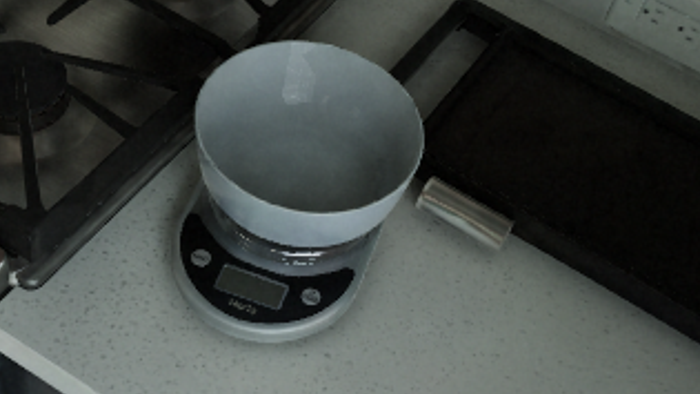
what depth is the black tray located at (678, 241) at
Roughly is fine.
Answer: 0.90 metres
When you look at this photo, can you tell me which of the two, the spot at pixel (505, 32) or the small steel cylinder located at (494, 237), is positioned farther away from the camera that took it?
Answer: the spot at pixel (505, 32)
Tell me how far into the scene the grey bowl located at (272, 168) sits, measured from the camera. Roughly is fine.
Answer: 0.84 metres
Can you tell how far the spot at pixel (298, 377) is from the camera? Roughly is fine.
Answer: 0.78 metres
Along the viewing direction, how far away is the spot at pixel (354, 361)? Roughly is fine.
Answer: 0.79 metres
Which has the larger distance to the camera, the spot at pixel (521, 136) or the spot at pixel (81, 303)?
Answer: the spot at pixel (521, 136)
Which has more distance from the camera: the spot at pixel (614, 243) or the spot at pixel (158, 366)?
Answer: the spot at pixel (614, 243)
